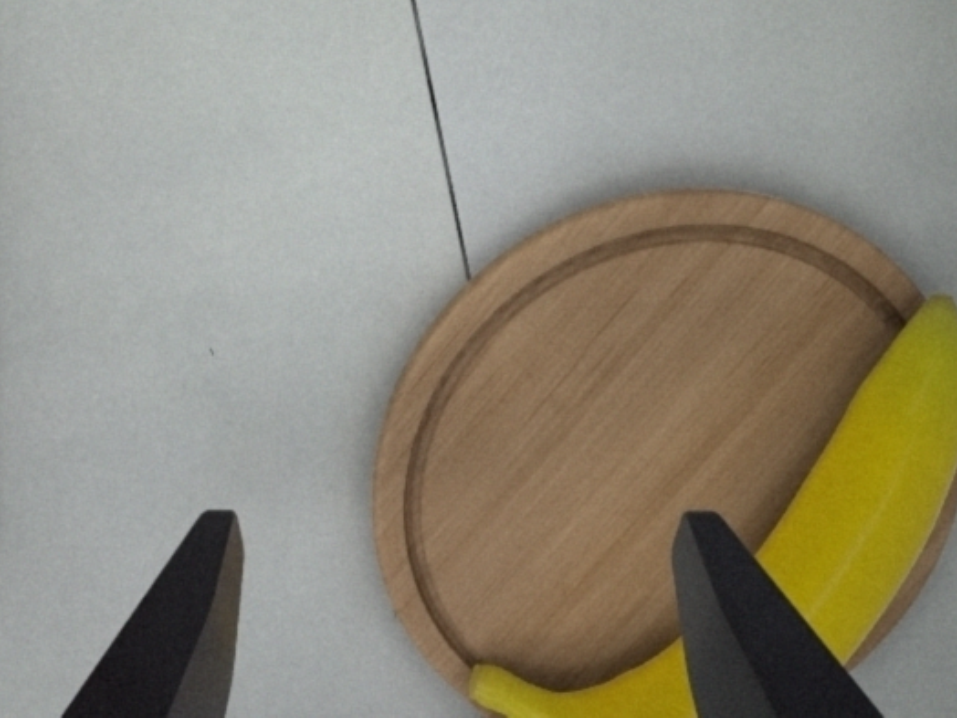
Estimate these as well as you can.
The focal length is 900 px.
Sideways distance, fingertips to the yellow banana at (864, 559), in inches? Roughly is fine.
Probably 5 in to the right.
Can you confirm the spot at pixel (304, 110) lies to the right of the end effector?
Nope
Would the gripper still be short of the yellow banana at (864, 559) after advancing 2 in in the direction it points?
Yep
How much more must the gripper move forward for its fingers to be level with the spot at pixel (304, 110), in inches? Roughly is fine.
I'd say 6 in.
